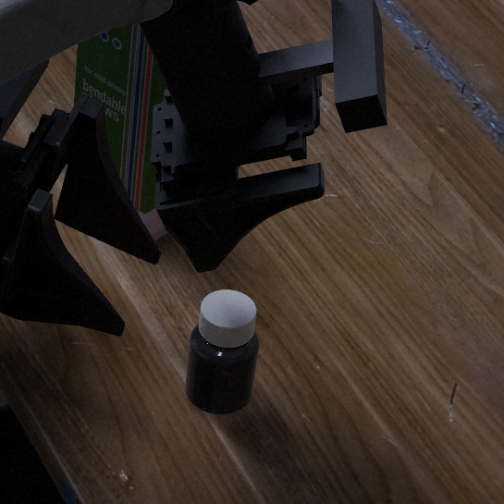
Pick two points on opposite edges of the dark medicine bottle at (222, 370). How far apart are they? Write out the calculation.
Actual size ~ 4.6 cm
Edges: (186, 367), (255, 374)
Apparent size = sqrt((255 - 186)**2 + (374 - 367)**2) = 69 px
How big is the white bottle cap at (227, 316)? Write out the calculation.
Actual size ~ 4.1 cm
Edges: (227, 289), (227, 347)
Apparent size = 347 - 289 = 58 px
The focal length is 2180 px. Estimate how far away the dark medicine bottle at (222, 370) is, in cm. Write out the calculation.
Distance from the camera = focal length * actual size / apparent size = 2180 * 4.6 / 69 = 145.3 cm
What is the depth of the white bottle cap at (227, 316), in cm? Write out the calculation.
Distance from the camera = focal length * actual size / apparent size = 2180 * 4.1 / 58 = 154.1 cm
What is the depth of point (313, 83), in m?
1.316
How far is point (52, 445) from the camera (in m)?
1.440
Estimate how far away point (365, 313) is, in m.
1.571
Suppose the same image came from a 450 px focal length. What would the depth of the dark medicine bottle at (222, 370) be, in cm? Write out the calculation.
Distance from the camera = focal length * actual size / apparent size = 450 * 4.6 / 69 = 30.0 cm
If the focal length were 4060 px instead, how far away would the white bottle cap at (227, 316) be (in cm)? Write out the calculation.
Distance from the camera = focal length * actual size / apparent size = 4060 * 4.1 / 58 = 287.0 cm
